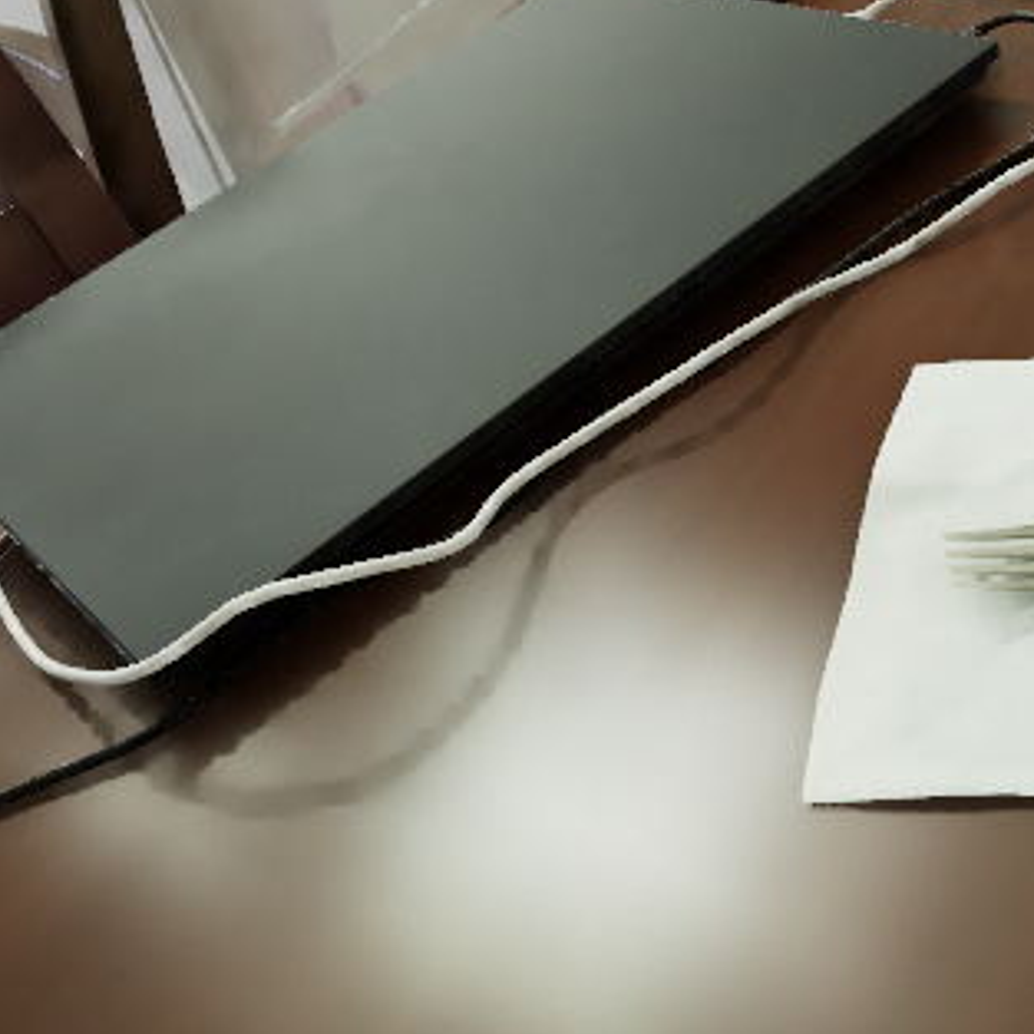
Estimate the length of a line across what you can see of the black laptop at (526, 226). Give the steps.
Real size ≈ 32.7 cm
Edges: (16, 545), (862, 16)
Size in pixels = √((862 - 16)² + (545 - 16)²) = 998 px
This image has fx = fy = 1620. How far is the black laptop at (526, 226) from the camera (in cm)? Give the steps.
Depth = focal length · real size / size in pixels = 1620 · 32.7 / 998 = 53.1 cm
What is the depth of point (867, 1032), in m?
0.279
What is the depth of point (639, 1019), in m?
0.296
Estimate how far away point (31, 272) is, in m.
0.633
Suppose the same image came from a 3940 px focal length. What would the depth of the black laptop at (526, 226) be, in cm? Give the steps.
Depth = focal length · real size / size in pixels = 3940 · 32.7 / 998 = 129.1 cm
